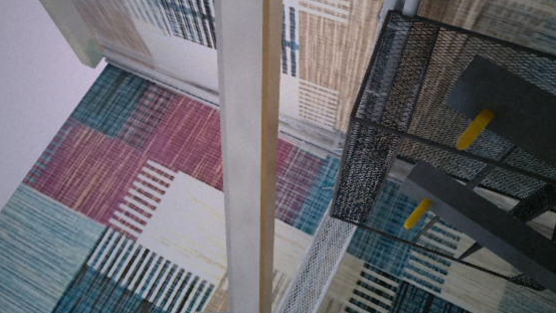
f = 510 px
dist the flat panel at pixel (253,166) to the point at (460,221) ... 24.7cm
dist the point at (425,142) to the point at (292,287) ... 35.2cm
dist the point at (539,281) to the point at (406,225) ... 7.1cm
dist the point at (254,145) to the point at (502,240) ... 24.5cm
distance camera to the flat panel at pixel (253,166) ... 4.6cm
the point at (292,287) depth from viewpoint ... 70.6cm
which farther the point at (539,281) or the point at (254,145) ... The point at (539,281)
the point at (425,142)/the point at (460,221) closer to camera ... The point at (460,221)
